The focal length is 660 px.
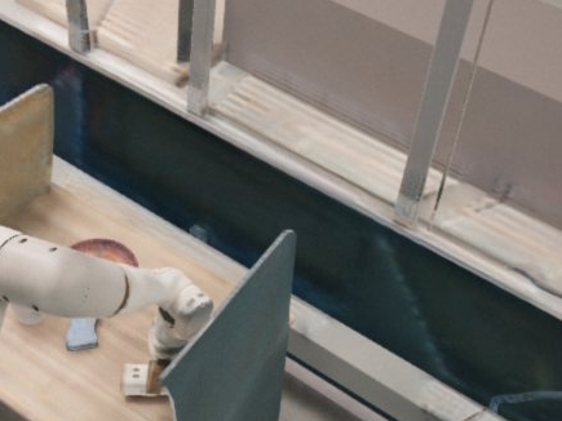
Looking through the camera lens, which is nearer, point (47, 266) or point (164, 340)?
point (47, 266)

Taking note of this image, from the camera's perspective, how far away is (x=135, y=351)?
61.51 inches

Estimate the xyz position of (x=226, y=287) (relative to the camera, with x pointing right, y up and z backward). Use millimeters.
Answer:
(-147, -206, -1738)

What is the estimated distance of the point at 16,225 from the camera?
1.790m

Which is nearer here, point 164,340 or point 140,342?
point 164,340

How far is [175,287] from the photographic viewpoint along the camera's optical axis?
1237mm

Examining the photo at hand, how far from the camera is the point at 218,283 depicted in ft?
5.721

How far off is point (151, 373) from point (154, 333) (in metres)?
0.094

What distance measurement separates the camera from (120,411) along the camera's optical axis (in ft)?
4.758

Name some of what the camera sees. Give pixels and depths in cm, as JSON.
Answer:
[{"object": "blue grey sponge", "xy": [84, 332], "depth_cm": 155.9}]

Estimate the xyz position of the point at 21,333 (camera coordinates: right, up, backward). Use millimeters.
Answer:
(-626, -297, -1555)

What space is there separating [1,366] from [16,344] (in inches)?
2.49

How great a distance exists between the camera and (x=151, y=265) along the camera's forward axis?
1756 millimetres

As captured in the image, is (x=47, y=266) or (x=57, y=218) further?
(x=57, y=218)

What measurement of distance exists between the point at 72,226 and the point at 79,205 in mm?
82

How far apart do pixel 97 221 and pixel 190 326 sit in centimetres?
71.2

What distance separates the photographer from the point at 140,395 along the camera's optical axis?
1483 millimetres

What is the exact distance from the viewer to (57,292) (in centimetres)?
90.3
